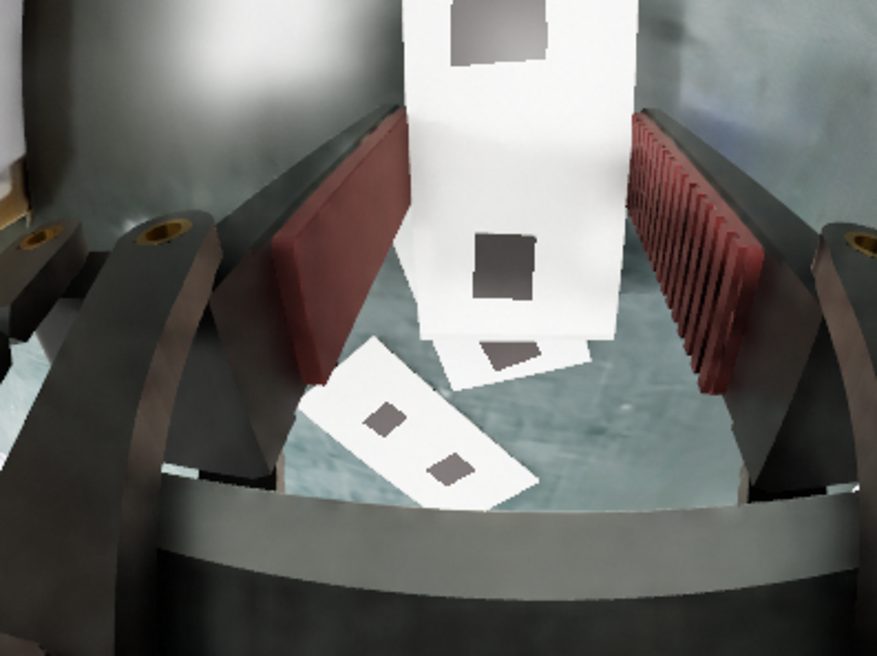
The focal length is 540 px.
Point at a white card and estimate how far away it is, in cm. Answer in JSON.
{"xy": [540, 29], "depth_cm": 10.4}
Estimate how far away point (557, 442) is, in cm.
20.4
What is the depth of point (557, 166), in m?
0.12
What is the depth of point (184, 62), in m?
0.14
